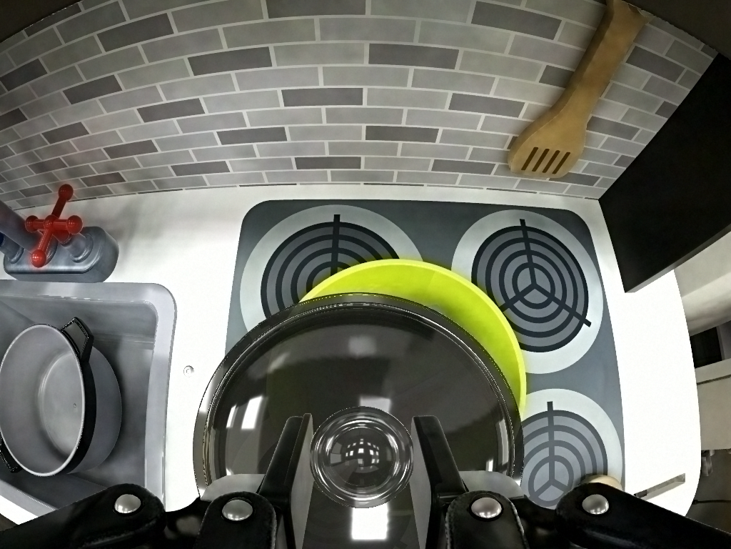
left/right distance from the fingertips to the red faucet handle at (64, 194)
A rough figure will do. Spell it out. Eight inches left.
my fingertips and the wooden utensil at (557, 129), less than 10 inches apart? Yep.
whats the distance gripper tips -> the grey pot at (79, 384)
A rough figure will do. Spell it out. Twelve inches.
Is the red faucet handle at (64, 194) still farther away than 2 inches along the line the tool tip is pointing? Yep.
